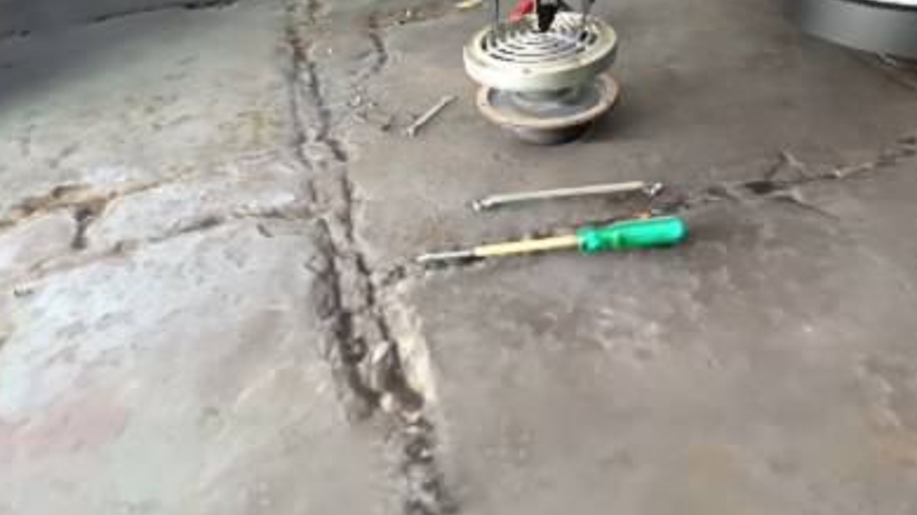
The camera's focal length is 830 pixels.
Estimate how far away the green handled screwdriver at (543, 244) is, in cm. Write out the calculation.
Real size ≈ 21.6 cm
Edges: (418, 260), (686, 226)
Size in pixels = √((686 - 418)² + (260 - 226)²) = 270 px
Distance from the camera = focal length × real size / size in pixels = 830 × 21.6 / 270 = 66.4 cm
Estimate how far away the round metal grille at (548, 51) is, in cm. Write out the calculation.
Real size ≈ 14.0 cm
Edges: (465, 57), (615, 47)
Size in pixels = √((615 - 465)² + (57 - 47)²) = 150 px
Distance from the camera = focal length × real size / size in pixels = 830 × 14.0 / 150 = 77.5 cm
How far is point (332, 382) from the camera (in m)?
0.58
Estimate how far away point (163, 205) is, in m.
0.80
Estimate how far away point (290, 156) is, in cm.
85.2
